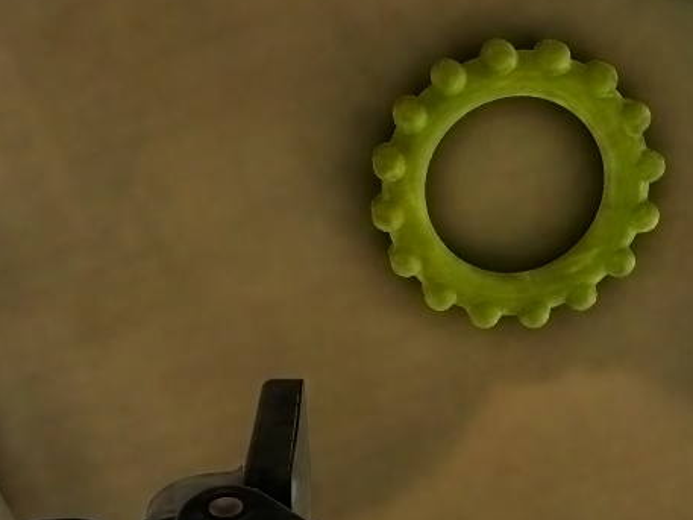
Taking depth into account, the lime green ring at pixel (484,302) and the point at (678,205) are 2 inches apart.
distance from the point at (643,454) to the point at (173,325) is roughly 5 inches
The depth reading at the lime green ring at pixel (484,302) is 9 inches.
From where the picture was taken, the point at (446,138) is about 9 inches away.
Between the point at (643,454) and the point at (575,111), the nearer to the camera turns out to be the point at (575,111).
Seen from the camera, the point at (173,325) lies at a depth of 9 inches.
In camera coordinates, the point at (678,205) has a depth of 9 inches.
